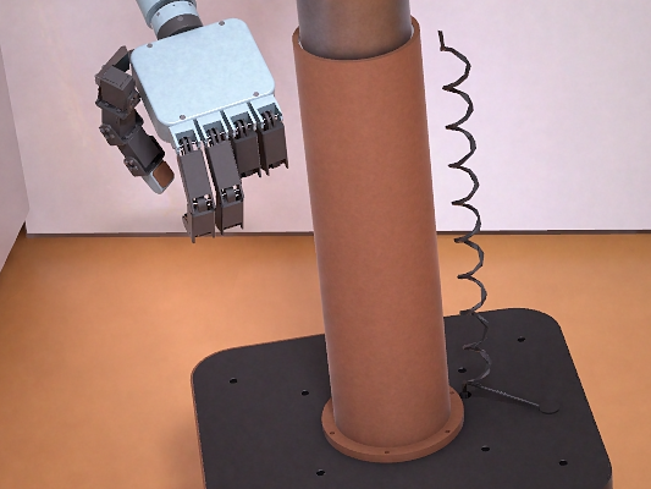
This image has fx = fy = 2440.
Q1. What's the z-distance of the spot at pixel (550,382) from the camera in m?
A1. 3.32 m.

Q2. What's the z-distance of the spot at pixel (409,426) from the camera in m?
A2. 3.19 m.

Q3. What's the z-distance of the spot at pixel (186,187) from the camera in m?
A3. 2.08 m.

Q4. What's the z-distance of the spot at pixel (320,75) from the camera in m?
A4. 2.94 m.

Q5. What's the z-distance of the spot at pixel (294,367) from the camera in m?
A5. 3.41 m.

